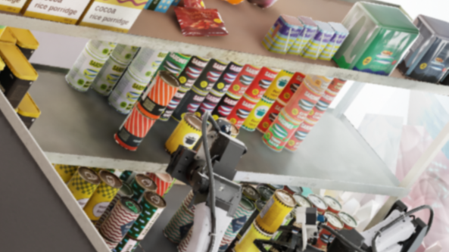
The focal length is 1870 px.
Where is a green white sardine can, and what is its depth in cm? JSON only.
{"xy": [126, 101], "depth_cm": 389.7}
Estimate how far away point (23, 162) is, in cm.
294.8
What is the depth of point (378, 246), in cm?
418.1
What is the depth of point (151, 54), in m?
3.842
